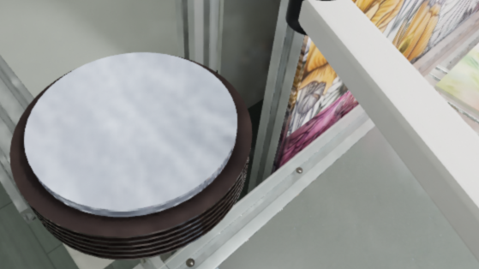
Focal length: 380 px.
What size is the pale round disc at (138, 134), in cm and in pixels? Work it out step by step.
Actual size ≈ 17.8 cm
Opposite edges: (24, 134), (236, 134)
Apparent size = 236 - 24 = 212 px
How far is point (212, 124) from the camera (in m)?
0.35
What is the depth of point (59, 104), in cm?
34.6
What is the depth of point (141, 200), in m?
0.29
